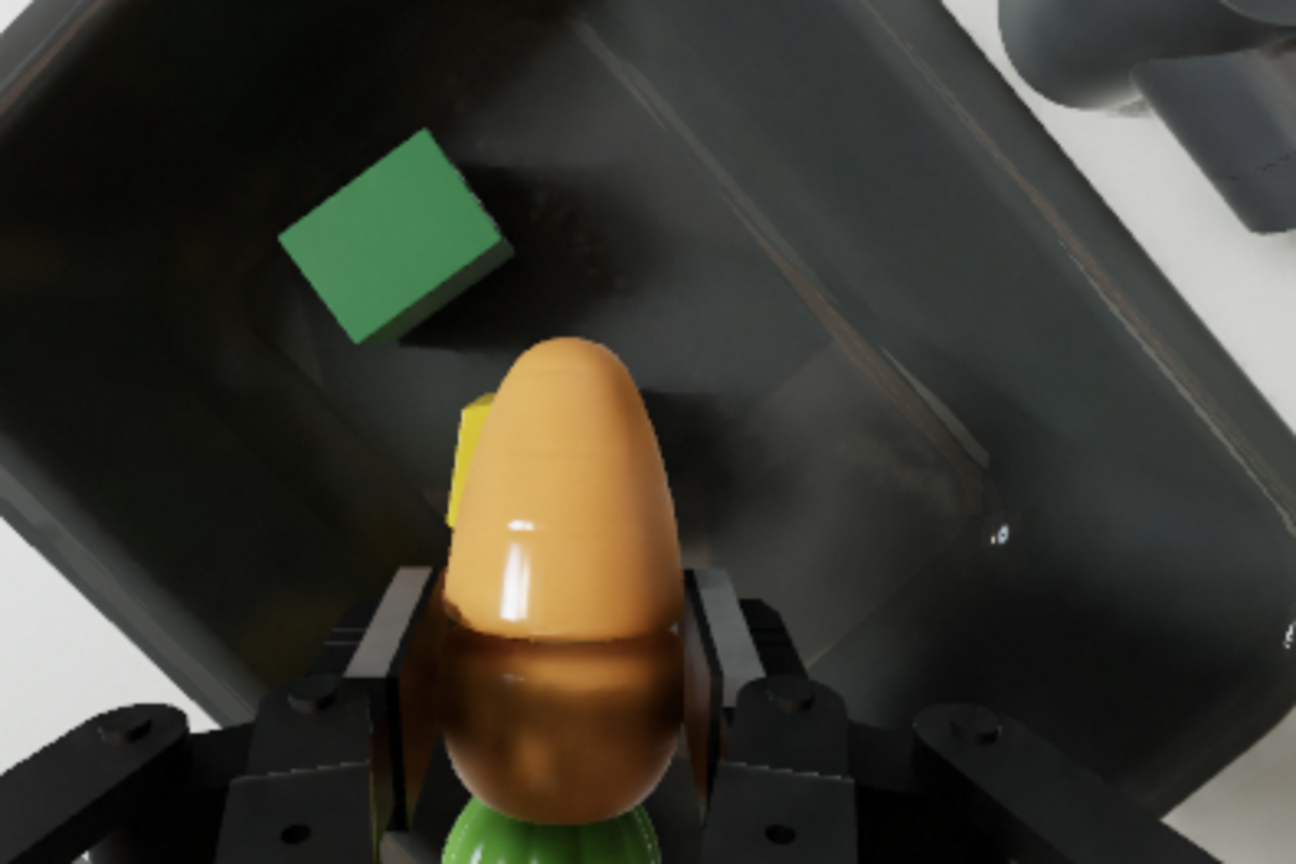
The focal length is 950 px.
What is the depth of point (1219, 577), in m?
0.188
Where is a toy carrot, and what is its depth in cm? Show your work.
Position in the image: (590, 567)
Edges: (562, 337), (562, 640)
Apparent size = 640 - 337 = 303 px
True size: about 4.3 cm
Depth = focal length * true size / apparent size = 950 * 4.3 / 303 = 13.5 cm
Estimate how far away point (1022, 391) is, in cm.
20.8
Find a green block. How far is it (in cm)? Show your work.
Position in the image: (417, 220)
Edges: (323, 297), (471, 189)
Apparent size = sqrt((471 - 323)^2 + (297 - 189)^2) = 183 px
True size: about 3.7 cm
Depth = focal length * true size / apparent size = 950 * 3.7 / 183 = 19.2 cm
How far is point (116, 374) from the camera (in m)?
0.202
